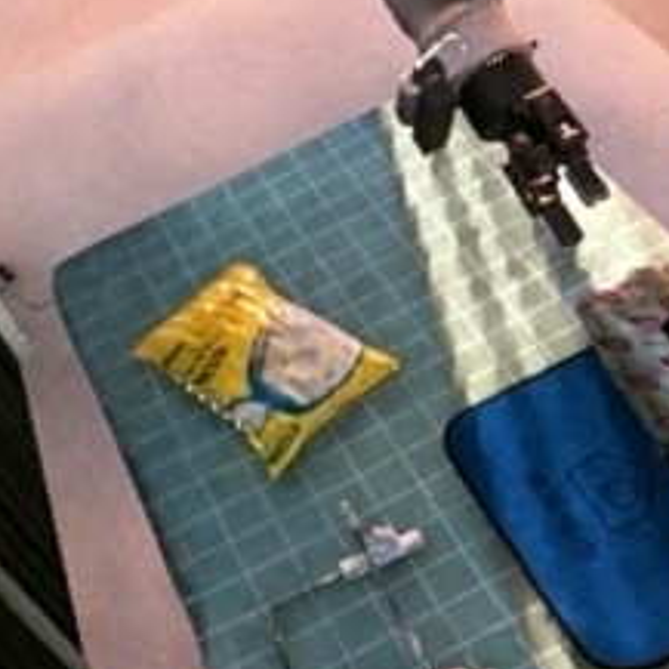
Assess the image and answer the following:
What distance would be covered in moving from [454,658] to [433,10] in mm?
571

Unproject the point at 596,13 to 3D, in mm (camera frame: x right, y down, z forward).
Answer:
(591, -734, 2438)

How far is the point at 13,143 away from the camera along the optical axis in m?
2.532

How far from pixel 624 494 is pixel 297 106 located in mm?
1615

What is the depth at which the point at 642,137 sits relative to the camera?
7.175 feet

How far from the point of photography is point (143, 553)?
1.805 m

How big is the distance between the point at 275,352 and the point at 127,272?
28.0 cm

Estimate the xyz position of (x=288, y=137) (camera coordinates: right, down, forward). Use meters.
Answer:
(-0.108, -0.450, 2.370)

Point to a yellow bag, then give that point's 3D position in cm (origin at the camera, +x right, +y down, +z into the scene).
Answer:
(257, 362), at (-8.2, 2.8, 110.0)

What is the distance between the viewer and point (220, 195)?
1.332 metres

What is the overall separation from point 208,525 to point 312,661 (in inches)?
6.79

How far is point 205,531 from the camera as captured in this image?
3.440ft

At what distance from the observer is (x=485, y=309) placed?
115.8 cm

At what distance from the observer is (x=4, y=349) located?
6.565 feet

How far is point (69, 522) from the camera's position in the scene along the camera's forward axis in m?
1.863
